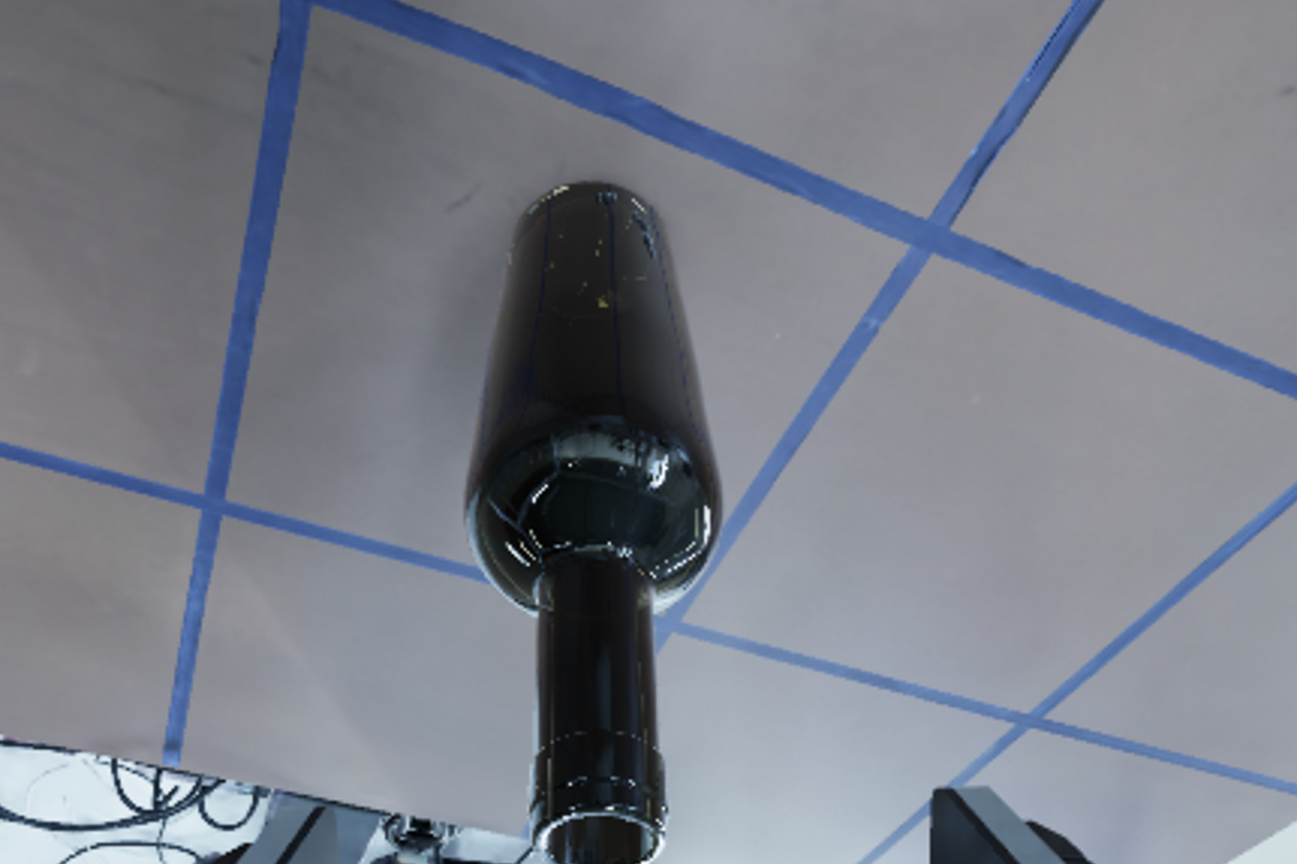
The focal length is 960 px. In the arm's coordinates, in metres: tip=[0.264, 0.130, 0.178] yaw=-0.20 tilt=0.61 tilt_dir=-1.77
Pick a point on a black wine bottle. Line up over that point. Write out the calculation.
Black wine bottle: pixel (639, 498)
Spot straight below the gripper: (601, 144)
Gap right in the picture ≈ 0.005 m
Gap up in the picture ≈ -0.021 m
Picture right, in the arm's axes = (cos(yaw), sin(yaw)) = (cos(-0.20), sin(-0.20)) = (0.980, -0.199)
Picture up, in the arm's axes = (-sin(yaw), cos(yaw)) = (0.199, 0.980)
Move = gap right × picture right + gap up × picture up = 0.005 × (0.980, -0.199) + (-0.021) × (0.199, 0.980) = (0.001, -0.022) m
Target = tip + move = (0.264, 0.130) + (0.001, -0.022) = (0.265, 0.108) m
Length of the move = √(0.001² + (-0.022)²) = 0.022 m
Lined up before moving (within 0.02 m)? 0.022 ≥ 0.02, so no
